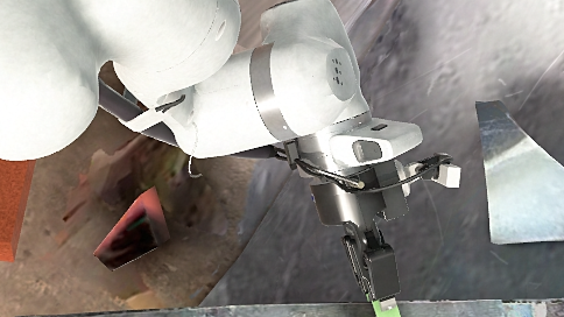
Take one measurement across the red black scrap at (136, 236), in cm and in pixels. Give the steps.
Real span: about 5.2 cm
Edge pixels: (122, 217), (148, 252)
Apparent span = sqrt((148 - 122)^2 + (252 - 217)^2) = 44 px
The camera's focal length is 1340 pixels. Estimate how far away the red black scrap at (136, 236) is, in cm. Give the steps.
Depth = focal length * real span / apparent span = 1340 * 5.2 / 44 = 158.4 cm
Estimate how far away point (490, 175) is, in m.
1.575
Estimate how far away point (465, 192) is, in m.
1.611
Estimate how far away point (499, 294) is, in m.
1.538
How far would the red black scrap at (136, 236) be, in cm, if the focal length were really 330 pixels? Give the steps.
Depth = focal length * real span / apparent span = 330 * 5.2 / 44 = 39.0 cm
